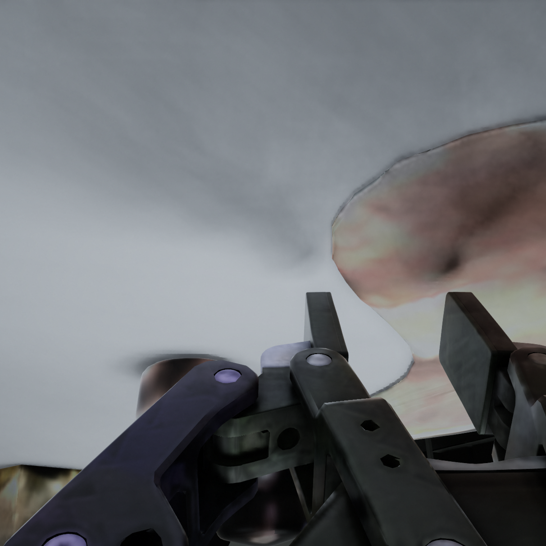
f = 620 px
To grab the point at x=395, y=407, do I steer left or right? right
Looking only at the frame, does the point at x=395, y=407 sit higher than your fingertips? no
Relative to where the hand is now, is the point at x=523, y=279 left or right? right
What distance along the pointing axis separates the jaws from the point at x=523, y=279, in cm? 1.1
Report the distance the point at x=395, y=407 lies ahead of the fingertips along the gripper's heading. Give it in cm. 12.4
